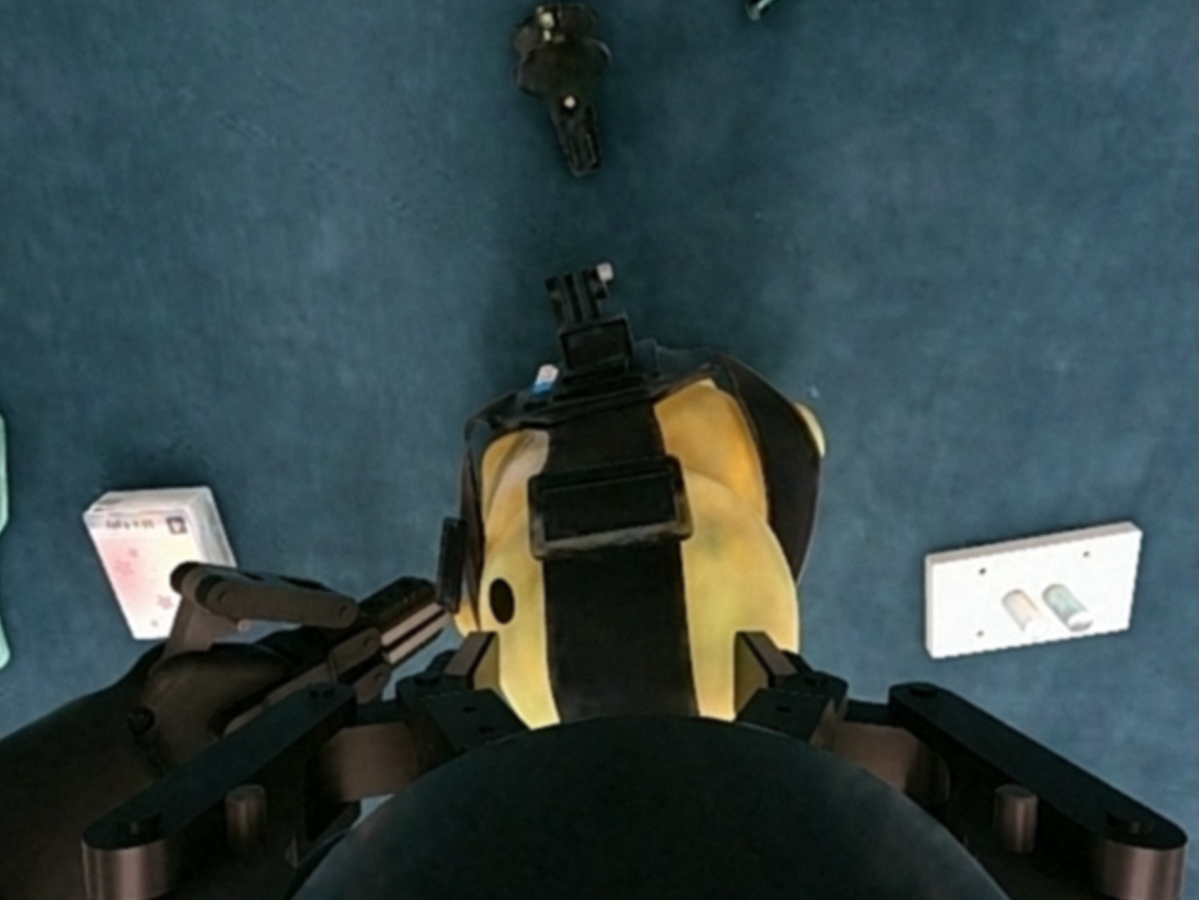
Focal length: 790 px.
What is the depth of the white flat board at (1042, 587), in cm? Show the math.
Physical span ≈ 10.2 cm
Endpoints: (927, 605), (1134, 574)
Span in pixels = sqrt((1134 - 927)^2 + (605 - 574)^2) = 209 px
Distance = focal length * physical span / span in pixels = 790 * 10.2 / 209 = 38.6 cm
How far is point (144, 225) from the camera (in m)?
0.326
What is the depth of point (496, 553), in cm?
22.1
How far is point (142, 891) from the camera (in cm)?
9.4
